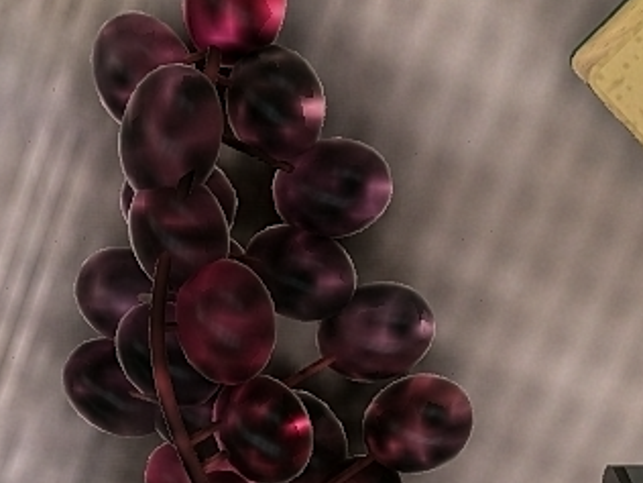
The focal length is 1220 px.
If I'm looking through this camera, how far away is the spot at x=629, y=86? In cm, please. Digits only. 18.4
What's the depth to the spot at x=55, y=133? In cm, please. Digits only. 21.6
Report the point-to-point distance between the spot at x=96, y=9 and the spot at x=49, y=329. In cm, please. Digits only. 5.9
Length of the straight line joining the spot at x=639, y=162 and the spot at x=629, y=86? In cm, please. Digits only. 3.8
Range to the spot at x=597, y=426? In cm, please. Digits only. 23.1
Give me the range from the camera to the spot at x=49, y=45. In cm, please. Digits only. 21.2
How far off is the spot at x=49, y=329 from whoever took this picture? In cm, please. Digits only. 22.5
